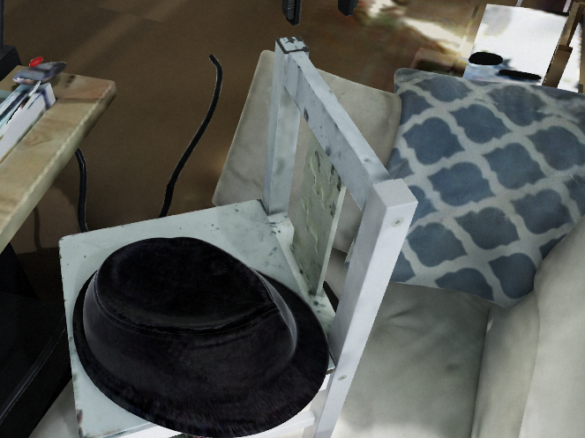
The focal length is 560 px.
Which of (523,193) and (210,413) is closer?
(210,413)

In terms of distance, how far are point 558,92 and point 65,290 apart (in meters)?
0.855

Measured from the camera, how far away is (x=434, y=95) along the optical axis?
3.277ft

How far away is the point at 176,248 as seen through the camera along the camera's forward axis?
1.891ft

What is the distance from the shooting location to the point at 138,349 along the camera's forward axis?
51.6 centimetres

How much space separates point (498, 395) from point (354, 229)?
14.61 inches

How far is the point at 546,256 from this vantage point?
3.006 ft

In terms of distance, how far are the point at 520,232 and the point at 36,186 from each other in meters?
0.734

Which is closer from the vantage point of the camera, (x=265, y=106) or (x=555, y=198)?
(x=555, y=198)

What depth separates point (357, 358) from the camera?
613 millimetres

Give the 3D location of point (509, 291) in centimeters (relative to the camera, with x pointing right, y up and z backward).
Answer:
(35.9, -11.9, -93.2)

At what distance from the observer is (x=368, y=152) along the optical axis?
18.70 inches

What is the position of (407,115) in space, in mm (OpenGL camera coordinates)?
(208, 187, -1007)

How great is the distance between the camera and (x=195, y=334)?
19.50 inches

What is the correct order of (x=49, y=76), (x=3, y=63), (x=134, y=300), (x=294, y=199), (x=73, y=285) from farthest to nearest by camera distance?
(x=294, y=199), (x=3, y=63), (x=49, y=76), (x=73, y=285), (x=134, y=300)

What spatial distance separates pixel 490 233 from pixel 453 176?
0.111 m

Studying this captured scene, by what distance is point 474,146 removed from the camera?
0.933 m
